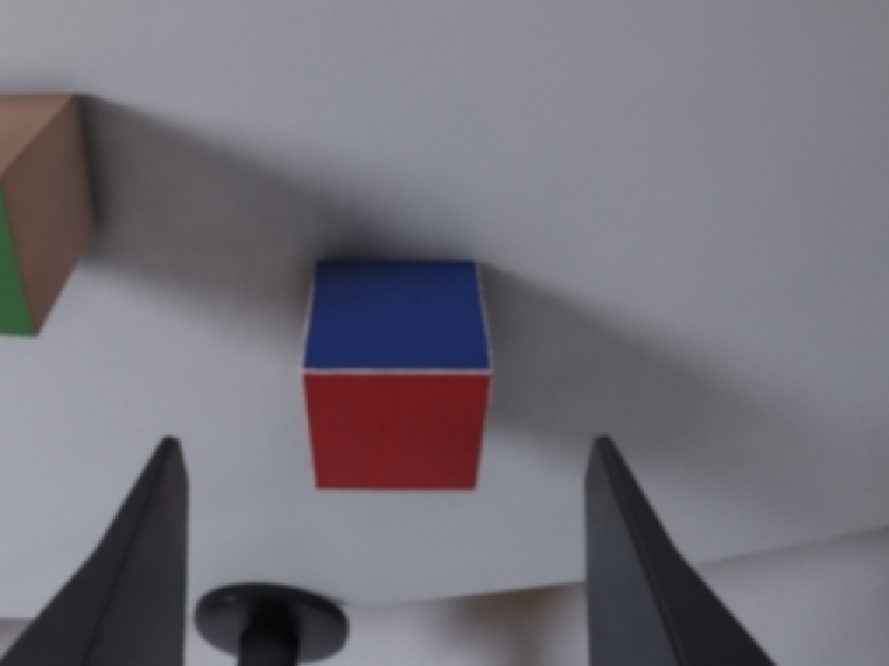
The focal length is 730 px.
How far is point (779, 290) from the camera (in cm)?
18.5
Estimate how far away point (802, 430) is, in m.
0.23
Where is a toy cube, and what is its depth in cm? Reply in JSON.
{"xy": [399, 351], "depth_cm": 15.5}
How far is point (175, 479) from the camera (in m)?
0.12
